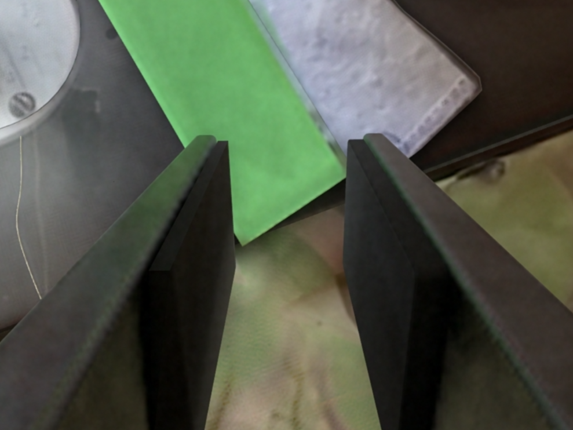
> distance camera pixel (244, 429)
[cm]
13.5 centimetres or so.
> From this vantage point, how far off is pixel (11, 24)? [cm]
Close to 13.8 centimetres.
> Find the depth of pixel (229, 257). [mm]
Depth: 90 millimetres.
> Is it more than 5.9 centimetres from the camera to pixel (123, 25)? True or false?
True
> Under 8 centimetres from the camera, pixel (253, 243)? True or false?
False
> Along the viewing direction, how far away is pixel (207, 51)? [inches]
Roughly 5.3 inches.
